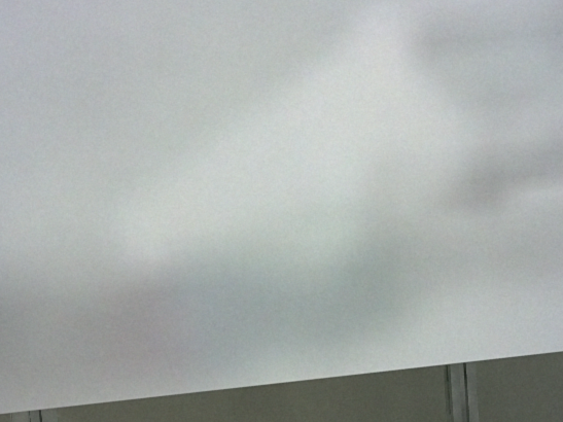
* **camera range to pixel x=18, y=420 (m):** 1.89
* **range pixel x=466, y=398 to pixel x=472, y=383 (m):** 0.03
* **camera depth of pixel x=50, y=410 (m):** 1.90
* **pixel x=472, y=383 z-depth (m):** 3.14
* **pixel x=474, y=402 distance from lens (m):** 3.14
